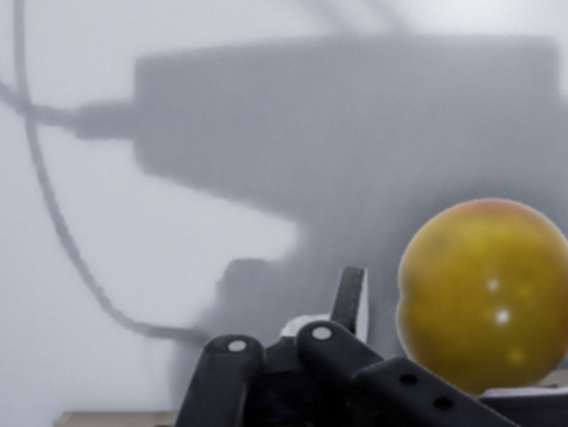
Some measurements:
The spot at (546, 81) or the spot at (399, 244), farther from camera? spot at (399, 244)
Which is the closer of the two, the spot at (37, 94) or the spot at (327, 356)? spot at (327, 356)
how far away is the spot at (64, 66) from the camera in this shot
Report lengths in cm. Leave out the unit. 17.8
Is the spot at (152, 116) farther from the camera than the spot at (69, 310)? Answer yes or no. no
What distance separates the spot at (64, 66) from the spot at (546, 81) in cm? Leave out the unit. 17.3
